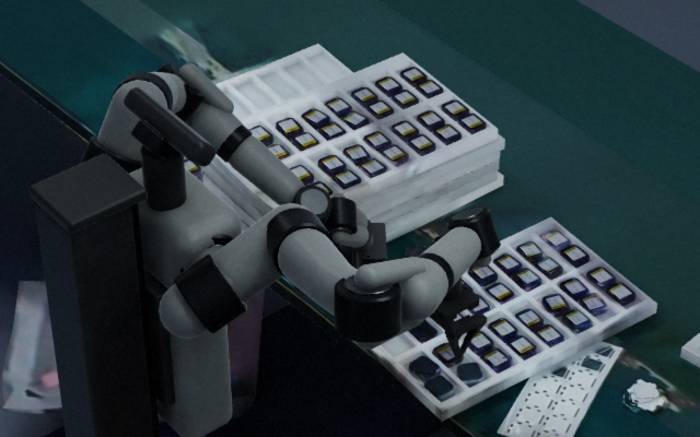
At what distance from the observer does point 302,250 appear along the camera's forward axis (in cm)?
288.4

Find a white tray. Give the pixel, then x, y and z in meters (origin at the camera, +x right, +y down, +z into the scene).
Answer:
(412,349), at (0.102, 0.213, 3.485)

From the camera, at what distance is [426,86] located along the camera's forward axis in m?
3.855

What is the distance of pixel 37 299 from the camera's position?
4.367 m

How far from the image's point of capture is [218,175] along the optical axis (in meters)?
3.736

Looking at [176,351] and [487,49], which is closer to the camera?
[176,351]

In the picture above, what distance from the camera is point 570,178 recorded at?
12.680 ft

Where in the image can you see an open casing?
(508,333)

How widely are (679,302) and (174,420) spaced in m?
0.911

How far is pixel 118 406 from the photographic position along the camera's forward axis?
3.150 metres

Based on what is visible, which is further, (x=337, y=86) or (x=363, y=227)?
(x=337, y=86)

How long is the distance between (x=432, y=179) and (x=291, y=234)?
825mm

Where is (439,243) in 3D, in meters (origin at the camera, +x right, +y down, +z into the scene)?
(0.122, 0.034, 2.915)

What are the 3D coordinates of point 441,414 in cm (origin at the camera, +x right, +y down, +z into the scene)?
(14.4, 31.0, 337.7)

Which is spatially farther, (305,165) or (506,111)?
(506,111)

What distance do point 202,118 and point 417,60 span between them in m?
0.846

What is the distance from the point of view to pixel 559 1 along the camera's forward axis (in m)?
4.312

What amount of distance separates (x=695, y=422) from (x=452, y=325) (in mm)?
508

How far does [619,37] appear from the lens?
4.210m
